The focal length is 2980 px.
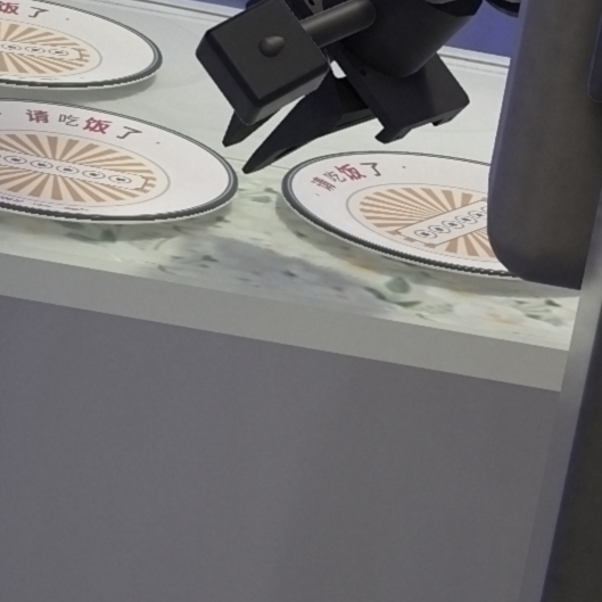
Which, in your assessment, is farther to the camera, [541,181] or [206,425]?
[206,425]

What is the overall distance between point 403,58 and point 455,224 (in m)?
0.166

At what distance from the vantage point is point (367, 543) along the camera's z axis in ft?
4.542

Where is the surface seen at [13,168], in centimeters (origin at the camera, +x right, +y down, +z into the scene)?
(-14.0, -6.4, 145.1)

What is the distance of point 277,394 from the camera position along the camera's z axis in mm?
1361

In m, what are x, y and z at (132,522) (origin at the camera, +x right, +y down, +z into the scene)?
(-0.078, 0.103, 1.390)

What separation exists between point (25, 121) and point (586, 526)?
0.635 m

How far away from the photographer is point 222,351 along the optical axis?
135.6cm

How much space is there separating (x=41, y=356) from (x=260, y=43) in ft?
0.628

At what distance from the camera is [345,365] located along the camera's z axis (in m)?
1.354

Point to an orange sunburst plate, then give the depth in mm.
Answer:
(146, 183), 1462 mm

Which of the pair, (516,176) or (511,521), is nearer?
(516,176)

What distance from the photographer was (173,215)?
4.602 ft

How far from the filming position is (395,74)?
4.395 feet

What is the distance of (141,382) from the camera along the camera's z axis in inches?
53.74

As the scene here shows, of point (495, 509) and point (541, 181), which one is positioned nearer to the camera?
point (541, 181)

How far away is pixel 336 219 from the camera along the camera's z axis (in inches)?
56.83

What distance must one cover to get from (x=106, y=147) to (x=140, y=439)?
7.70 inches
